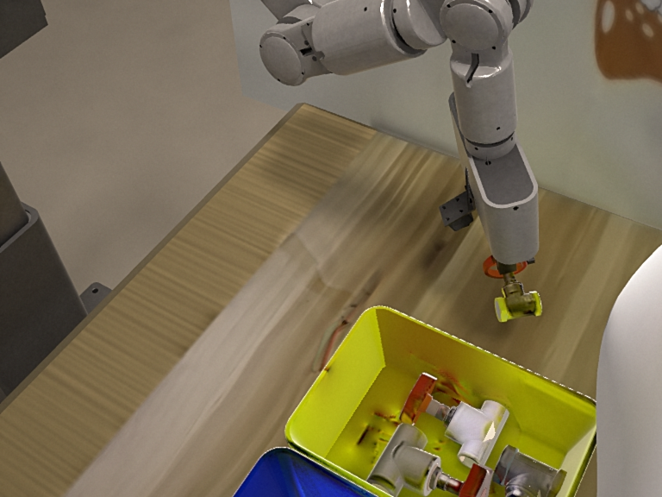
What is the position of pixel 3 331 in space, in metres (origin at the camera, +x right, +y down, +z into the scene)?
(-0.368, 0.093, 0.894)

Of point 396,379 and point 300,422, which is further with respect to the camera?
point 396,379

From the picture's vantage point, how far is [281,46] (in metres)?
0.822

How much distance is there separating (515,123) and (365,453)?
0.355 m

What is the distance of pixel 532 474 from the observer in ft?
2.420

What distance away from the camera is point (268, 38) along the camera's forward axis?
2.724ft

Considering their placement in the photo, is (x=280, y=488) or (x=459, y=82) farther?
(x=280, y=488)

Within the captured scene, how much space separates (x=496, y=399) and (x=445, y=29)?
37.4 centimetres

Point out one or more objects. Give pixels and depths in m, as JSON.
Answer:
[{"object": "white stop valve", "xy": [492, 418], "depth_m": 0.783}, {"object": "brass valve", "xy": [521, 302], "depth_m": 0.850}, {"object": "grey plastic stop valve", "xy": [397, 465], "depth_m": 0.753}]

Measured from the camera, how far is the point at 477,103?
0.666 meters

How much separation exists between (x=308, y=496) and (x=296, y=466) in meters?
0.038

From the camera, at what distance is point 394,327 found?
827 mm

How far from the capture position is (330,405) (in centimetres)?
79.1

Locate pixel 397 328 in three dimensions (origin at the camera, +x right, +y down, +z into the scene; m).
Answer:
(0.069, 0.083, 0.825)

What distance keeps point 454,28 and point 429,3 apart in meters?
0.061

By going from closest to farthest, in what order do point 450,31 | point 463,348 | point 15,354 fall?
1. point 450,31
2. point 463,348
3. point 15,354

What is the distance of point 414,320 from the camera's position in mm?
809

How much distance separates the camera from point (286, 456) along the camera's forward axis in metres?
0.728
